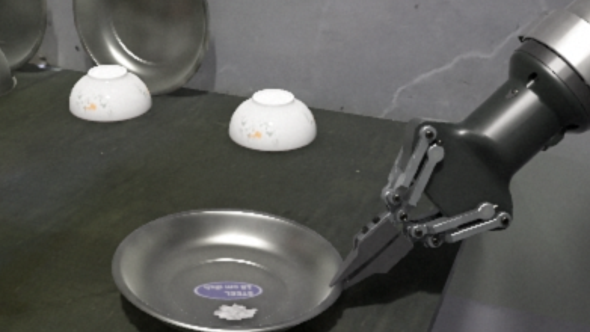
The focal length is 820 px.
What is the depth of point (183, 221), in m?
0.625
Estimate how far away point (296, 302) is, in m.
0.574
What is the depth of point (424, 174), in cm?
52.4
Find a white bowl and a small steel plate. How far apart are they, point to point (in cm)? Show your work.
White bowl: pixel (112, 85), depth ≈ 84.5 cm
Small steel plate: pixel (193, 288), depth ≈ 58.4 cm
Offset in the image plane ≈ 23.1 cm
Depth offset = 84.5 − 58.4 = 26.1 cm
Straight-line distance = √(offset in the image plane² + depth offset²) = √(23.1² + 26.1²) = 34.9 cm
